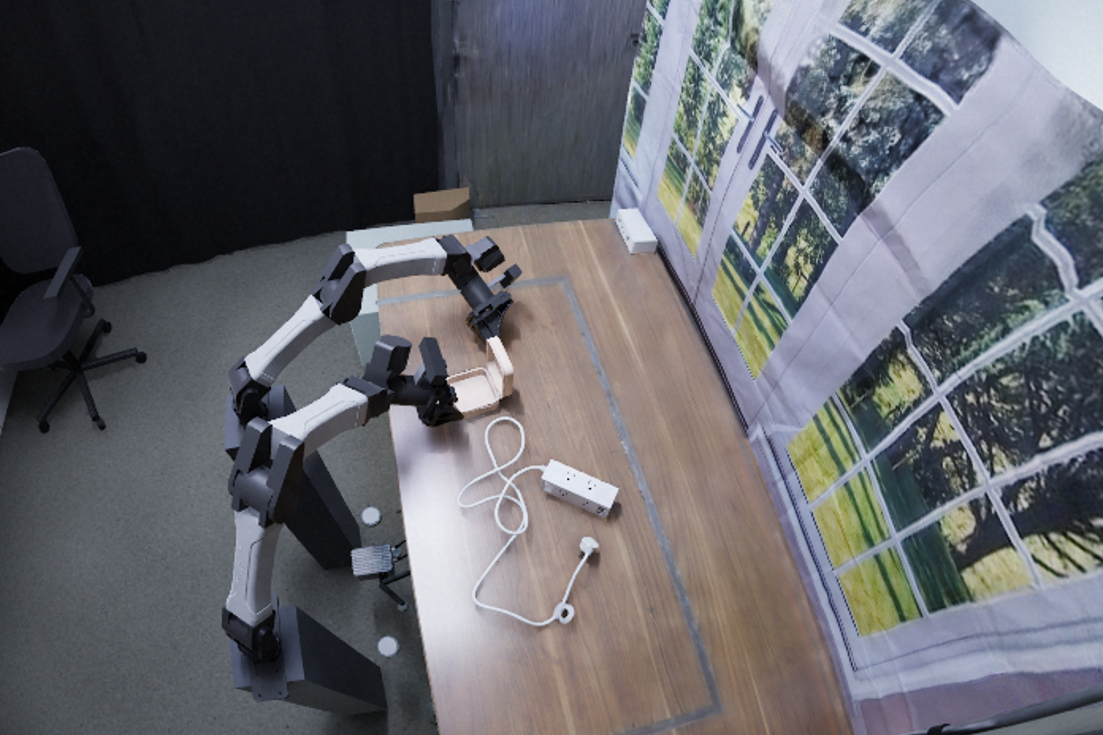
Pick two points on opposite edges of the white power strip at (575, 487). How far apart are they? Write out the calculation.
Actual span ~ 14.0 cm
Endpoints: (543, 473), (612, 503)
Apparent span = sqrt((612 - 543)**2 + (503 - 473)**2) = 75 px
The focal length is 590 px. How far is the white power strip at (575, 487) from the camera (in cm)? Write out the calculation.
Distance = focal length * actual span / apparent span = 590 * 14.0 / 75 = 110.1 cm
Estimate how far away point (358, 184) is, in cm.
248.7
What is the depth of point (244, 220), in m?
2.48
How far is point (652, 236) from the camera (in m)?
1.46
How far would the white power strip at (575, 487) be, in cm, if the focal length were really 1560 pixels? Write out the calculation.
Distance = focal length * actual span / apparent span = 1560 * 14.0 / 75 = 291.2 cm
